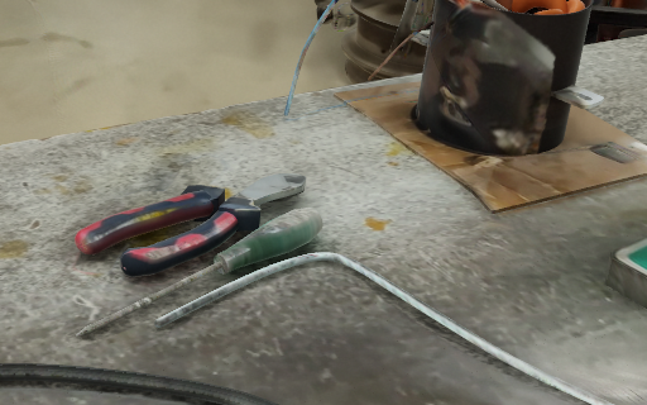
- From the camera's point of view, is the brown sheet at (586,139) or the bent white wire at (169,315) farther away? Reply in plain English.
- It would be the brown sheet.
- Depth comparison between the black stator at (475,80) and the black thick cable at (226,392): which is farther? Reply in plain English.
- The black stator.
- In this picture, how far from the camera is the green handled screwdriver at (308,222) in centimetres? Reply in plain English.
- Somewhere near 79.3 centimetres.
